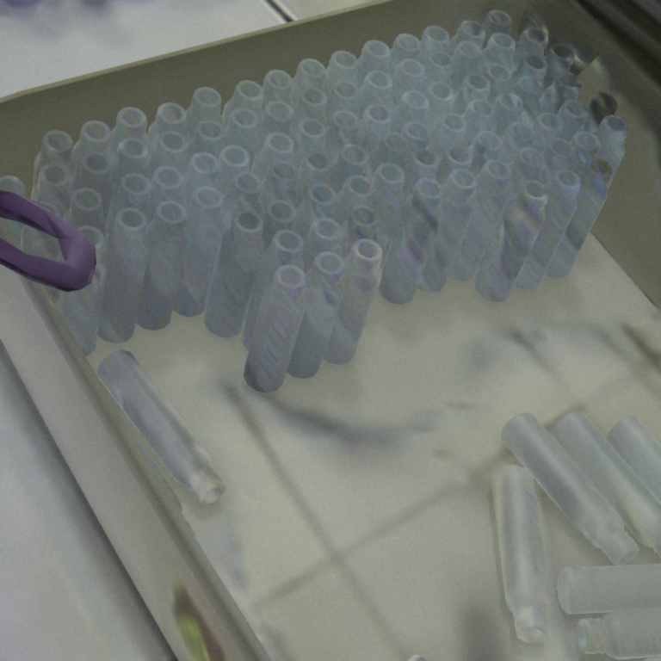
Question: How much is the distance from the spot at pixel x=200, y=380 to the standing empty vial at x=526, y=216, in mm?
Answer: Roughly 142 millimeters in a straight line.

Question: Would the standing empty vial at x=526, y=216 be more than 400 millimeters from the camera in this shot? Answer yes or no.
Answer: Yes

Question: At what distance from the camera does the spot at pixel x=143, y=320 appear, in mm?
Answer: The spot at pixel x=143, y=320 sits about 587 millimeters away.

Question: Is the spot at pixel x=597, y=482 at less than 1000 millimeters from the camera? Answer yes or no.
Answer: Yes

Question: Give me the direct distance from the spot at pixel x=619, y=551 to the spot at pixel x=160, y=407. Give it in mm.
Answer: That's roughly 176 millimeters.

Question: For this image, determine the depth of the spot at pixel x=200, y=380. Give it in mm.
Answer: The spot at pixel x=200, y=380 sits about 585 millimeters away.

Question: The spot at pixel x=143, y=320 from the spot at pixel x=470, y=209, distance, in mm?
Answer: approx 134 millimeters

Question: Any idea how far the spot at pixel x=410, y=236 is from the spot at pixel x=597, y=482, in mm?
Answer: ~118 millimeters

